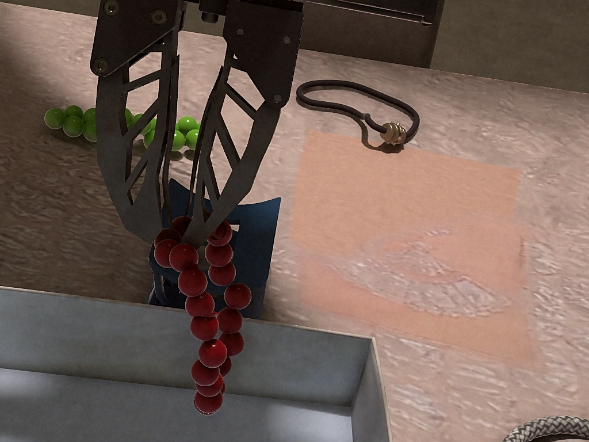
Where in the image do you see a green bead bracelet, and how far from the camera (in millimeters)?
[76,126], 815 millimeters

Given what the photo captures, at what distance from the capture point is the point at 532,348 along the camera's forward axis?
0.737 metres

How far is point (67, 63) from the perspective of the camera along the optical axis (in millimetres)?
881

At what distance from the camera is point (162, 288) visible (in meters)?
0.703

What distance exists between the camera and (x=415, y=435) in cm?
67.7

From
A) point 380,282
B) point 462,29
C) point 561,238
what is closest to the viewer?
point 380,282

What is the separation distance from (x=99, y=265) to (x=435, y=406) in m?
0.155

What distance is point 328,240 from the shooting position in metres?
0.783

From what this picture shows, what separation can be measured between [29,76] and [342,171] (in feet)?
0.536

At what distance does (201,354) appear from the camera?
58.0cm

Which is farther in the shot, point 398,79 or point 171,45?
point 398,79

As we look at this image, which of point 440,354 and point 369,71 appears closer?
point 440,354

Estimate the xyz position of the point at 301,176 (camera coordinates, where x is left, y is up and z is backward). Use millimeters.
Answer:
(-3, 21, -826)

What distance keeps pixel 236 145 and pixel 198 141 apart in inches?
10.50

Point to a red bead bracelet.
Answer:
[201, 305]

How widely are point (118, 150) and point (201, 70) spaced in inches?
12.84

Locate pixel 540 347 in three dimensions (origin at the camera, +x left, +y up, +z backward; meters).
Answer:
(-0.104, -0.053, -0.738)

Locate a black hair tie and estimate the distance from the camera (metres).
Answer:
(397,132), 0.851 metres

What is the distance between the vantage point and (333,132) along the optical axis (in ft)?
2.837

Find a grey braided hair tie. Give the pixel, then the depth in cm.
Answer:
[535, 429], 68.1 cm

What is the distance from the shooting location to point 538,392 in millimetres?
712
